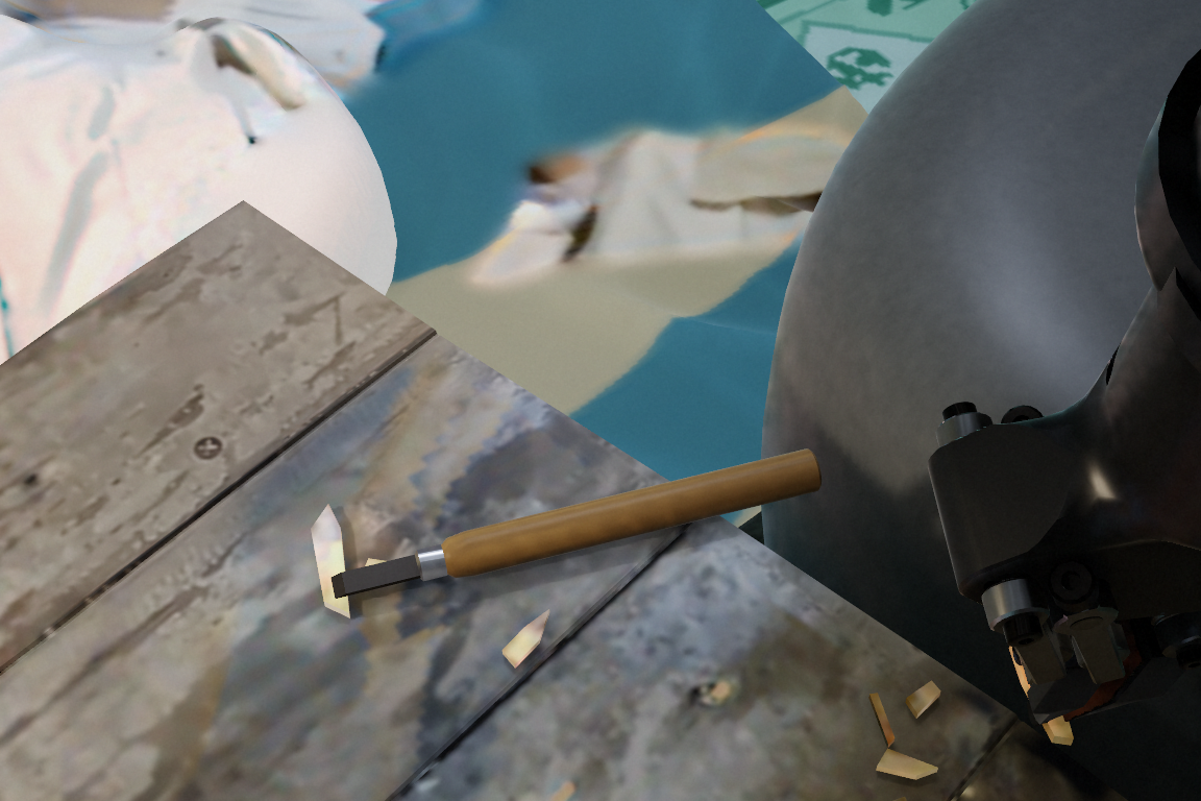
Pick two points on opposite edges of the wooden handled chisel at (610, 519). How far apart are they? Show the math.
Actual span ~ 13.7 cm
Opposite edges: (332, 586), (820, 469)
Span in pixels = sqrt((820 - 332)**2 + (586 - 469)**2) = 502 px
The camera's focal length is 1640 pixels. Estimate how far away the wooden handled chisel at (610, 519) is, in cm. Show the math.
Depth = focal length * actual span / span in pixels = 1640 * 13.7 / 502 = 44.8 cm
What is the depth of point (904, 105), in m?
0.626
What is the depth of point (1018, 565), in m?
0.264
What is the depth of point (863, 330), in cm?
55.8
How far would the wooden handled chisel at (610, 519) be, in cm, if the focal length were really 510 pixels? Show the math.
Depth = focal length * actual span / span in pixels = 510 * 13.7 / 502 = 13.9 cm
